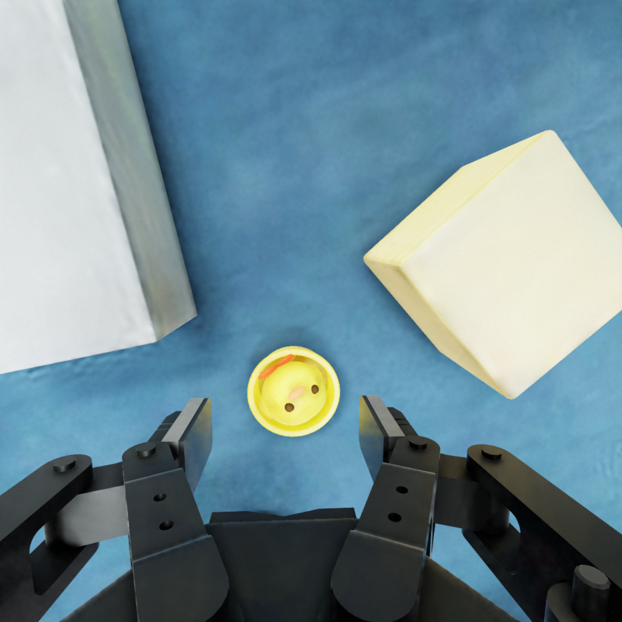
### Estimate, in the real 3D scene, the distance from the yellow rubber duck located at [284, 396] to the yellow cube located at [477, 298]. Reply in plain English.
Around 4 in.

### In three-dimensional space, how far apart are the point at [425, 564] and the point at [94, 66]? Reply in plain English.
Close to 7 in.

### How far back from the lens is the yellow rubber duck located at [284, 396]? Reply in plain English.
Approximately 7 in.

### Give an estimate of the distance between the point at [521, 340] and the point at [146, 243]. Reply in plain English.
That's roughly 6 in.

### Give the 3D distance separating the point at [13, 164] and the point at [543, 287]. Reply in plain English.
8 in or so.

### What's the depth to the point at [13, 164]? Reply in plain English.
5 in, roughly.

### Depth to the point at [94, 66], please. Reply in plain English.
That's 5 in.

